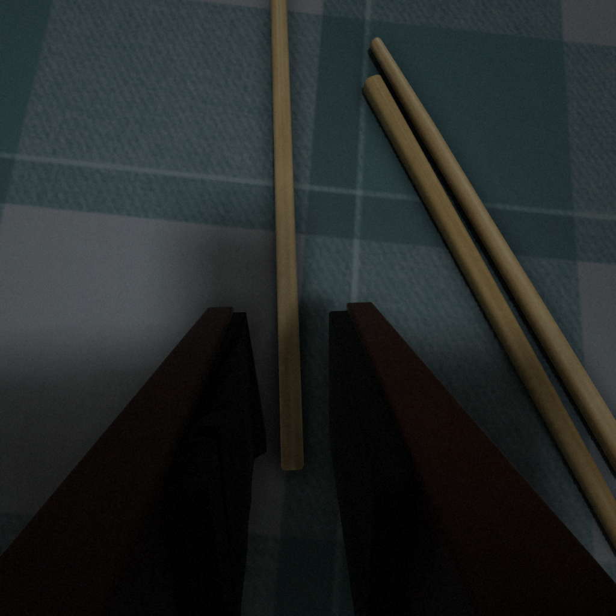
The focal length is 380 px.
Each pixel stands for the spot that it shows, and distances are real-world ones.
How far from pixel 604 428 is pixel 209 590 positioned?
9.6cm

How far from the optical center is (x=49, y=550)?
0.072 feet

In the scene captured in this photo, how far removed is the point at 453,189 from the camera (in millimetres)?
101

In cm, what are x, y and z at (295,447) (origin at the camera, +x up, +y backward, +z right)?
(-3.1, -8.5, -0.3)

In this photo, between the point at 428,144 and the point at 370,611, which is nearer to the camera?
the point at 370,611

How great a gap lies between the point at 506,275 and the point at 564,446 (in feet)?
0.140

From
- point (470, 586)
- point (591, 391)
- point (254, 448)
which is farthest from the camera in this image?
point (591, 391)

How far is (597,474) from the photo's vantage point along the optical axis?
0.087 metres

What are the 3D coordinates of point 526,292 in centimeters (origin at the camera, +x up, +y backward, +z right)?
(0.4, -9.4, 5.4)

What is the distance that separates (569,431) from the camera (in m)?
0.088

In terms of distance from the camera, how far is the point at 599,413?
8.9cm

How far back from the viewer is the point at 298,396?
0.087 m

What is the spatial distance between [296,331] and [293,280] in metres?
0.013

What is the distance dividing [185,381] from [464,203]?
88mm

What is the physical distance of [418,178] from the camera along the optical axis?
0.100m

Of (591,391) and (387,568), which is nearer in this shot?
(387,568)

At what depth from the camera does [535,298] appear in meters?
0.093
